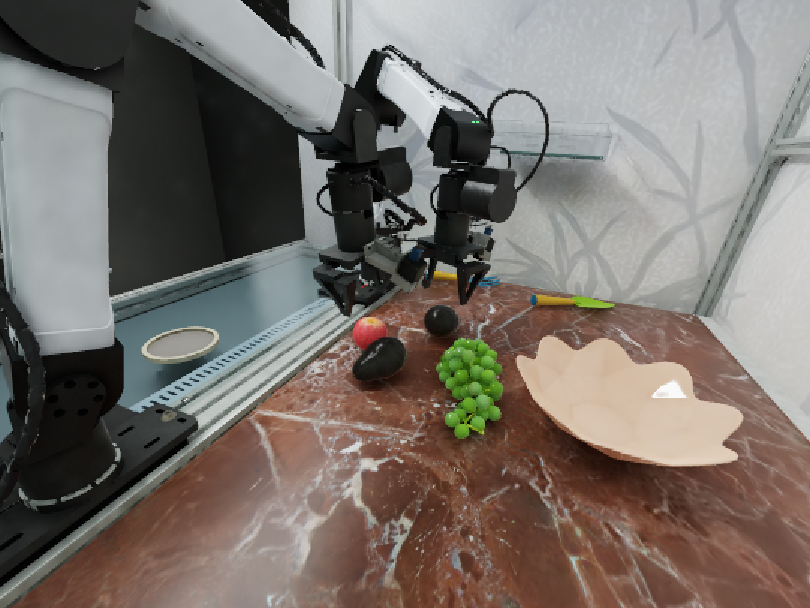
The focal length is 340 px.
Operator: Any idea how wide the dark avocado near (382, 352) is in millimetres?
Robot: 56 millimetres
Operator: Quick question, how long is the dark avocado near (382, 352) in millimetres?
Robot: 90 millimetres
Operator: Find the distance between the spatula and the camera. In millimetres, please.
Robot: 823 millimetres
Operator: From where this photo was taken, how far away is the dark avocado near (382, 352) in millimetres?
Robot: 500 millimetres
